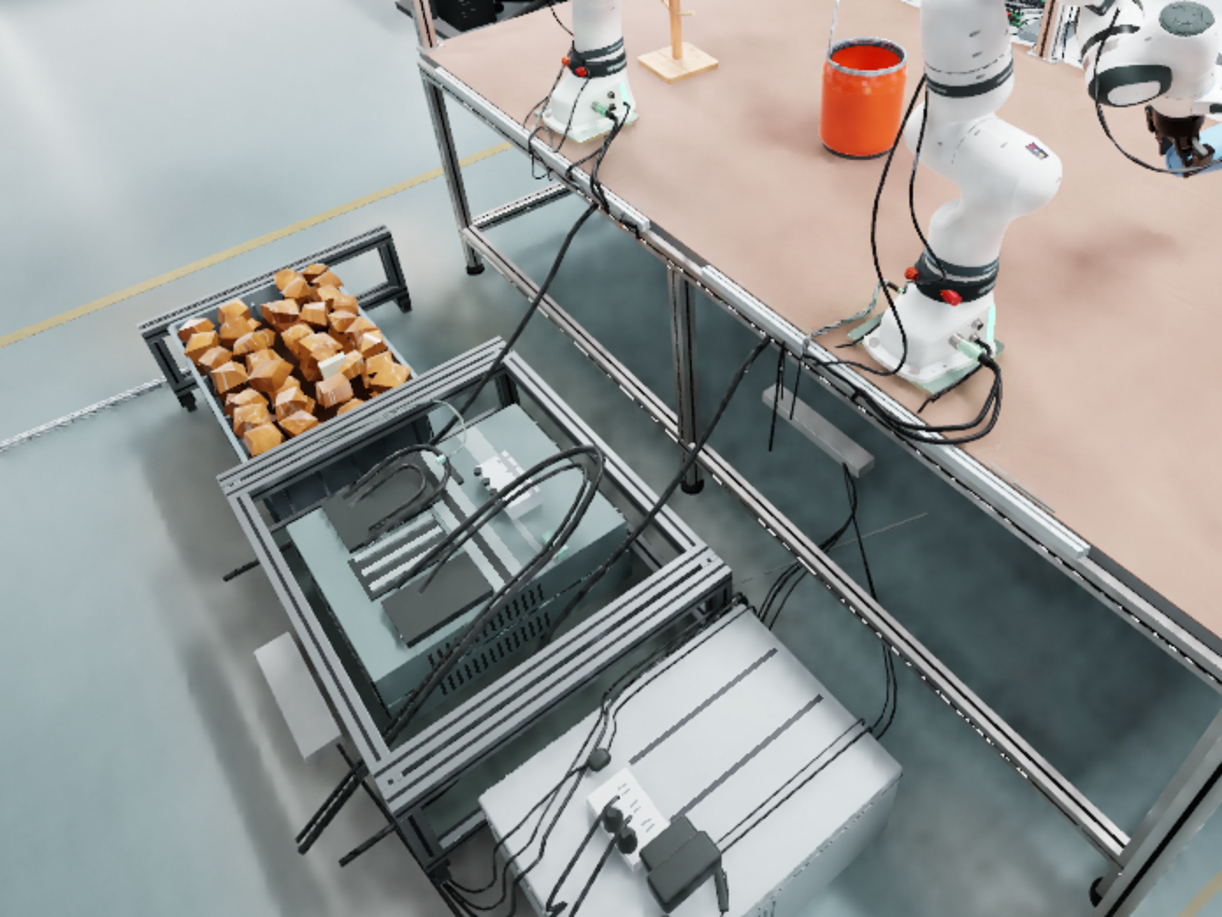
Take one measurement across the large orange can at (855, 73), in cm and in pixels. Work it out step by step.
True size ≈ 17.0 cm
Opposite edges: (823, 69), (905, 80)
Size in the image = sqrt((905 - 823)^2 + (80 - 69)^2) = 83 px
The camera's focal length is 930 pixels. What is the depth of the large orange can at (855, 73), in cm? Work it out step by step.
Distance from the camera = focal length * true size / size in the image = 930 * 17.0 / 83 = 190.5 cm
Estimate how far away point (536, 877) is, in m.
1.439
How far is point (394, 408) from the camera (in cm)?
212.8
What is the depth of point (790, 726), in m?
1.599
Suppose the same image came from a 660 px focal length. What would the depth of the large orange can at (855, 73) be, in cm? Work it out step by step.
Distance from the camera = focal length * true size / size in the image = 660 * 17.0 / 83 = 135.2 cm
